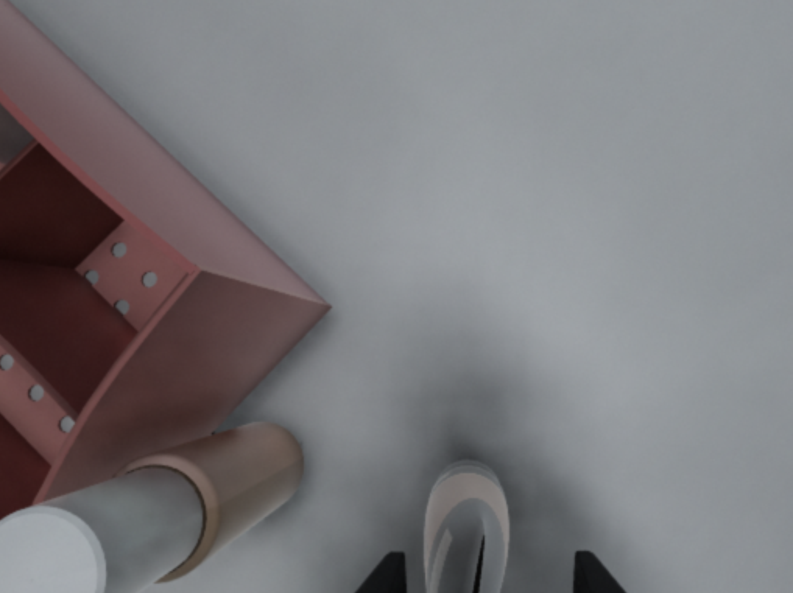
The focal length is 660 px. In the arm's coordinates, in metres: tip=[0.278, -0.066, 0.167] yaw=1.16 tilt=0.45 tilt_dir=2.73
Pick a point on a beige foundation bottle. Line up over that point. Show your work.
Beige foundation bottle: at (250, 480)
Spot straight below the gripper: (489, 479)
Gap right in the image ≈ -0.066 m
Gap up in the image ≈ 0.006 m
Image right, in the arm's axes = (cos(yaw), sin(yaw)) = (cos(1.16), sin(1.16)) = (0.399, 0.917)
Image up, in the arm's axes = (-sin(yaw), cos(yaw)) = (-0.917, 0.399)
Move = gap right × image right + gap up × image up = -0.066 × (0.399, 0.917) + 0.006 × (-0.917, 0.399) = (-0.032, -0.058) m
New position = tip + move = (0.278, -0.066) + (-0.032, -0.058) = (0.246, -0.124) m
Length of the move = √((-0.032)² + (-0.058)²) = 0.066 m
Lined up before the move (within 0.02 m)? 0.066 ≥ 0.02, so no
